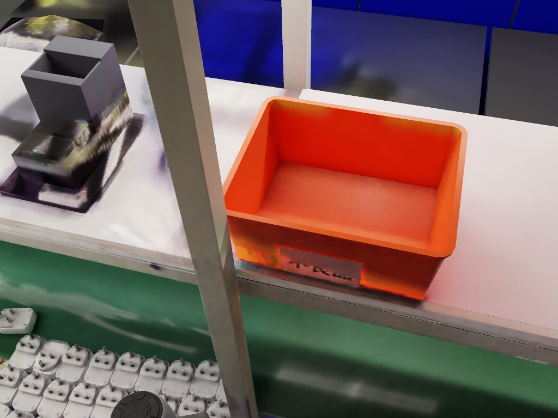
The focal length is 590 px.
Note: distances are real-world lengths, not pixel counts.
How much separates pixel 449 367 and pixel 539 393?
0.610 feet

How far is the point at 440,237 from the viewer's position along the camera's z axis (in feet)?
2.393

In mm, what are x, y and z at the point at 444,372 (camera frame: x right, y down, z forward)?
(357, 353, 1265)

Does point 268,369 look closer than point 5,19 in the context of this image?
Yes

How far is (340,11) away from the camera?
224.6 centimetres

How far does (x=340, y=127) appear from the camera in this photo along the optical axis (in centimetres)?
84.4

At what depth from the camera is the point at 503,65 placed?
198.2cm

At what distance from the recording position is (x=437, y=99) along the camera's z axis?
6.144ft

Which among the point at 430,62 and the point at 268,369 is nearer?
the point at 268,369

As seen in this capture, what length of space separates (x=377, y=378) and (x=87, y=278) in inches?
29.29

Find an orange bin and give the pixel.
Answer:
(364, 226)

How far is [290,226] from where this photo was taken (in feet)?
2.246

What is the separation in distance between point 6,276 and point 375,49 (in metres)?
1.394

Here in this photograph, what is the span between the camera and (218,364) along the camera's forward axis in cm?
93.5

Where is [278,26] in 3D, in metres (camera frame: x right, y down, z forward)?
(-0.001, -0.681, 2.187)

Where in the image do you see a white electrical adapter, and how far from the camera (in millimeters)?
(23, 323), 1343 millimeters

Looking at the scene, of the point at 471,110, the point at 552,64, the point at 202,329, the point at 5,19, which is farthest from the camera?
the point at 5,19

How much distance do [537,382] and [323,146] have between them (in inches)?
29.98

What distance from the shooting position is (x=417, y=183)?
0.871 m
